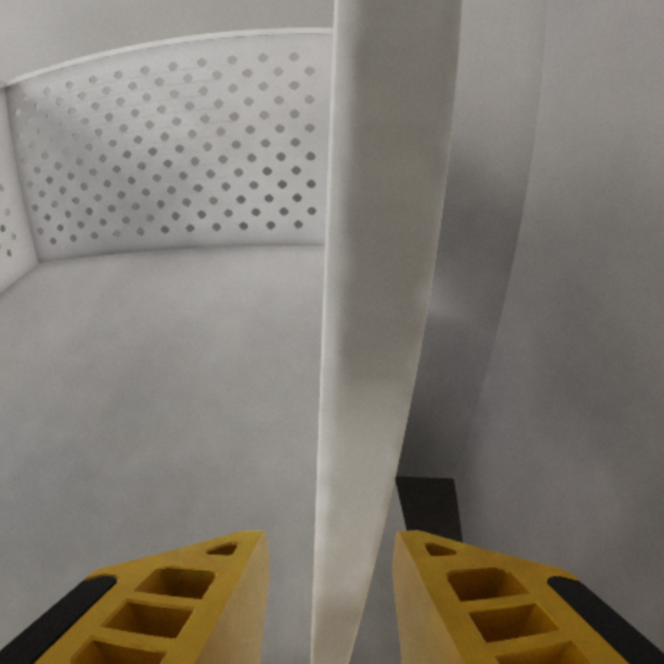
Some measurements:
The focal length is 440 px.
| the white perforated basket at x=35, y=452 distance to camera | 6.5 in. |
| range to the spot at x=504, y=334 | 30.7 in. |
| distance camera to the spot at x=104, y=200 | 14.6 in. |
